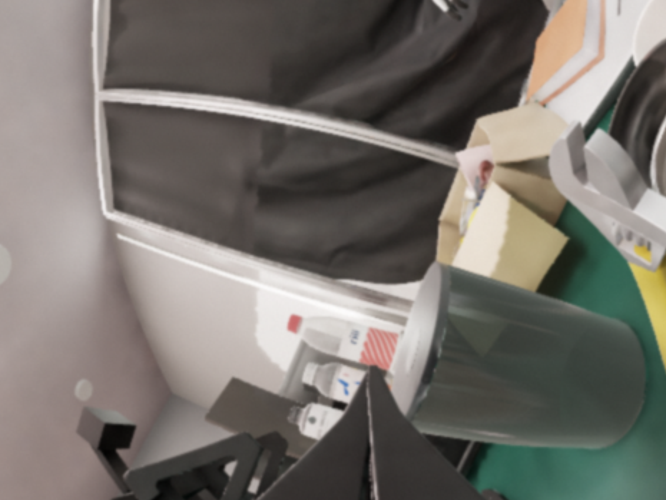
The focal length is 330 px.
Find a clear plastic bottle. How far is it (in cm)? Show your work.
Position in the image: (365, 348)
Opposite edges: (338, 356), (347, 321)
Size in the image = √((347 − 338)² + (356 − 321)²) = 36 px
Real size ≈ 6.0 cm
Distance = focal length × real size / size in the image = 330 × 6.0 / 36 = 55.0 cm
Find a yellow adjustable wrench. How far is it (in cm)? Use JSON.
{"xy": [593, 182], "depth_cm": 9.3}
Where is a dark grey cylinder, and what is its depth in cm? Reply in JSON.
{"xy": [524, 371], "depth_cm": 18.7}
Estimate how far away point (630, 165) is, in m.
0.081
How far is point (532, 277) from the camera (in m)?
0.345
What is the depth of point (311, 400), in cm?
88.0
